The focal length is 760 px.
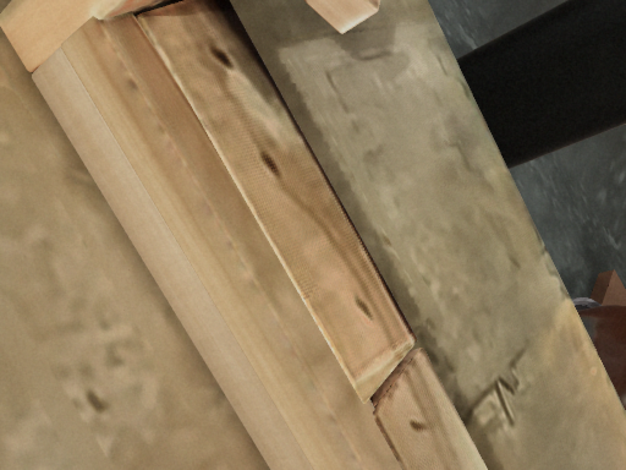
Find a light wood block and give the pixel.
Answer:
[218, 91]

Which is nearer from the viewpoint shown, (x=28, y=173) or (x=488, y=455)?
(x=28, y=173)

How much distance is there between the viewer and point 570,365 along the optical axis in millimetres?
494

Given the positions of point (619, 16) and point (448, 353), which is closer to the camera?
point (448, 353)

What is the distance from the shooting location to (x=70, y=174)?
277 mm

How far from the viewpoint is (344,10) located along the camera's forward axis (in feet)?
1.104

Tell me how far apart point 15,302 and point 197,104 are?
0.294ft

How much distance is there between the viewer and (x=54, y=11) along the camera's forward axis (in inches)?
9.97

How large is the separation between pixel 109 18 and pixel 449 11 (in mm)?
2031

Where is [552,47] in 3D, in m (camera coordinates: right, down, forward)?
(0.216, -0.170, 0.688)

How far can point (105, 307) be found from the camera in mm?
272

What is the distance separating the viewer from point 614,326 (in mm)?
1074

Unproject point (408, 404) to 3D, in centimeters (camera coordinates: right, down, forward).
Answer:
(3.7, 6.6, 29.6)

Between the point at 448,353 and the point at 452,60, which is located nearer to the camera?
the point at 448,353

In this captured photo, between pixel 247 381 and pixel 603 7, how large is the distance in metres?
0.528

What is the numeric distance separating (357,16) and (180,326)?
6.17 inches

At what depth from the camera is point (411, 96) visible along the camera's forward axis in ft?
1.481

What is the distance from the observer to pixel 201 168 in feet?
0.841
